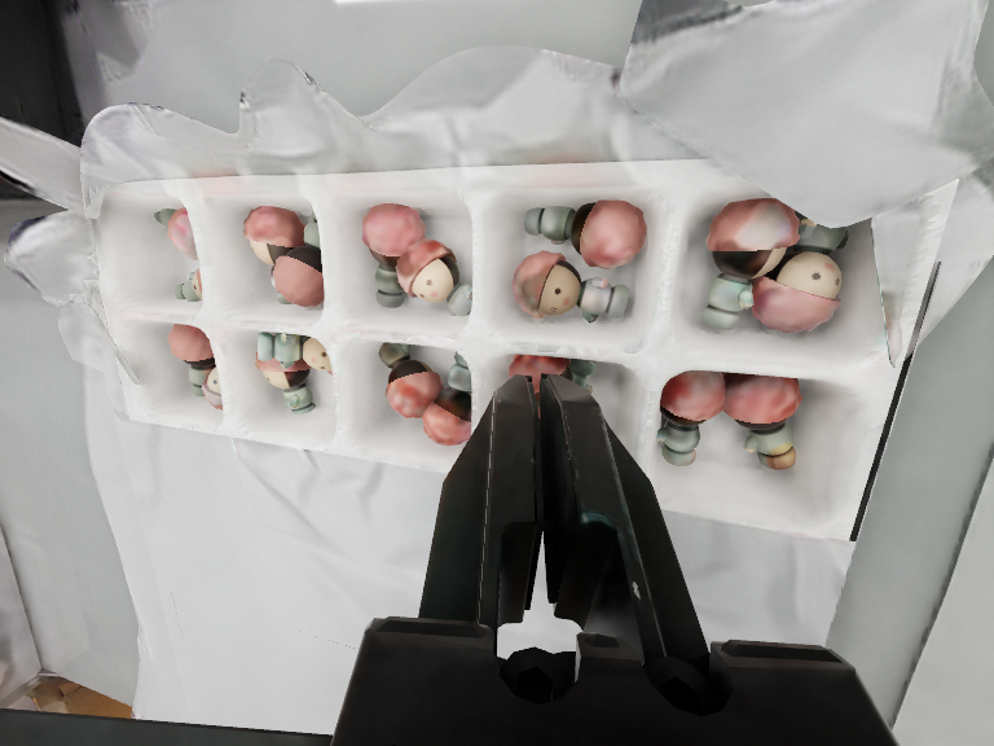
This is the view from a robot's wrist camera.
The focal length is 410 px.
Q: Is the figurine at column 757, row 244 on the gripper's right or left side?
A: Right, that's it.
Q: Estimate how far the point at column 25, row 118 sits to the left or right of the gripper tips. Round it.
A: Best guess: 8 in left.
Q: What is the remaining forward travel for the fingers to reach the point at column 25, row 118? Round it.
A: Roughly 3 in ahead of the tips.
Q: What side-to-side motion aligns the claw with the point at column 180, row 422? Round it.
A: Probably 5 in left.
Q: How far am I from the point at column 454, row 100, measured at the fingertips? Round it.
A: That's about 3 in.
